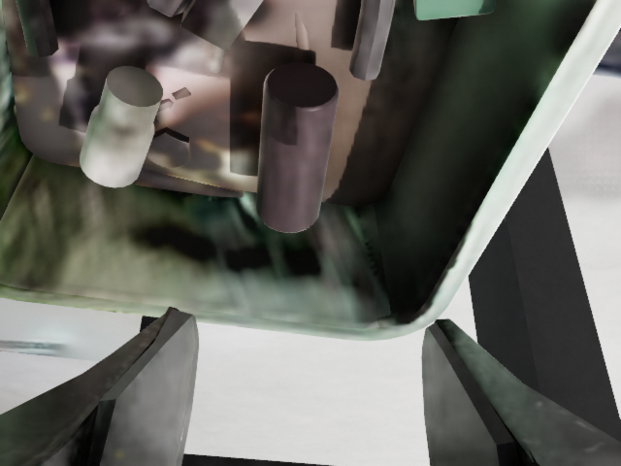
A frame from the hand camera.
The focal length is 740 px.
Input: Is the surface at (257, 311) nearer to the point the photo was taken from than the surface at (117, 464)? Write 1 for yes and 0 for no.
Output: 0
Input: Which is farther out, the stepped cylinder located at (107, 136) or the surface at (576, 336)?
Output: surface at (576, 336)
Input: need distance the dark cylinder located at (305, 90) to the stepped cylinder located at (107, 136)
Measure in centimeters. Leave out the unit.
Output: 5
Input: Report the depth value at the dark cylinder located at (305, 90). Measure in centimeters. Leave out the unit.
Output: 17
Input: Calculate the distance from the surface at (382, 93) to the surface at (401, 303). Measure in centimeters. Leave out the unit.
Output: 6
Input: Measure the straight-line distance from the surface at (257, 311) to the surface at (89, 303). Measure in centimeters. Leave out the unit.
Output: 5
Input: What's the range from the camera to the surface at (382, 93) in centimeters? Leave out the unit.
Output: 19
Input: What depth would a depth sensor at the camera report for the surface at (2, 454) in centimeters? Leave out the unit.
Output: 8
